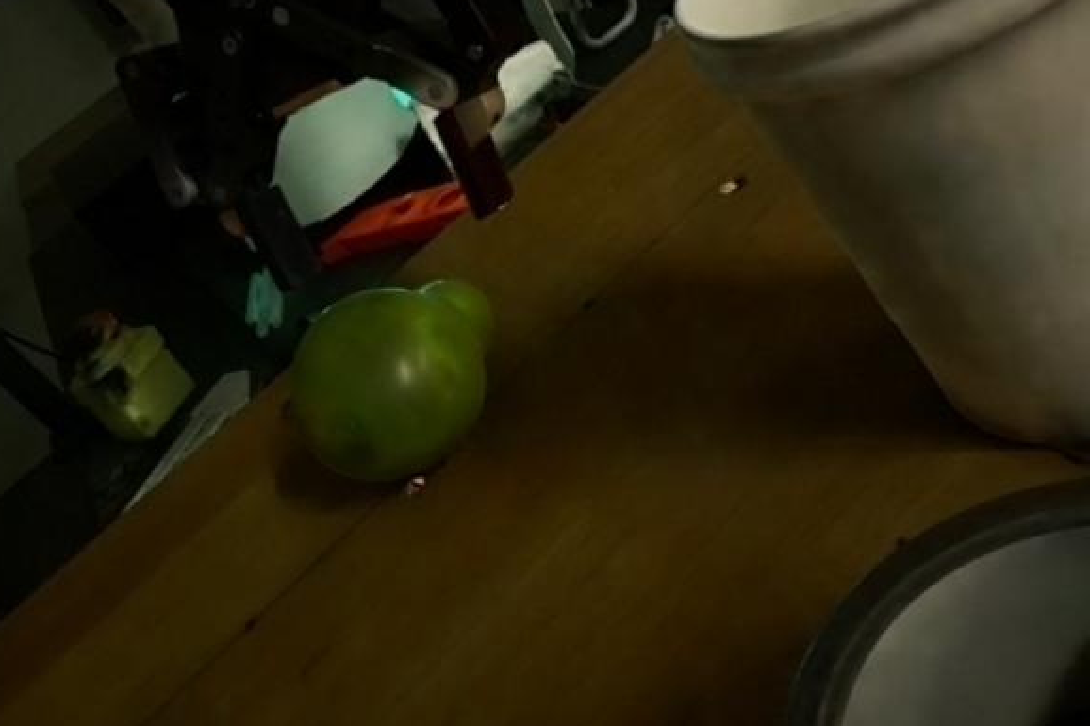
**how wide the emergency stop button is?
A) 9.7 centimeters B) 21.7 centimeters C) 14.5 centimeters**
A)

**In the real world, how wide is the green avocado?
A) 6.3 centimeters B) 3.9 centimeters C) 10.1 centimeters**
A)

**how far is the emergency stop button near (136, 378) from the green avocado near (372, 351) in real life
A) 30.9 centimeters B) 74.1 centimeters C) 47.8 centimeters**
C)

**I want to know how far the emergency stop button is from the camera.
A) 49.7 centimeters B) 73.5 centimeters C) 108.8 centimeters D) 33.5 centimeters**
B)

